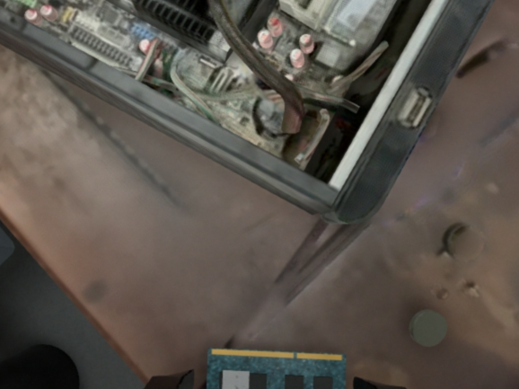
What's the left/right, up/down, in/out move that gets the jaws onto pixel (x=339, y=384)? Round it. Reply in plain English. 3 cm to the right, 0 cm down and 1 cm forward, relative to the hand.
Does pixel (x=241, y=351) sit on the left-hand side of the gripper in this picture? Yes
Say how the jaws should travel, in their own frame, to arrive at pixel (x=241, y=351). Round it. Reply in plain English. The hand-frame displacement from the fingertips to pixel (x=241, y=351) is 2 cm to the left, 1 cm up and 1 cm forward.
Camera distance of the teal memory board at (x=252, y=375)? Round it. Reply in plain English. Close to 22 cm.
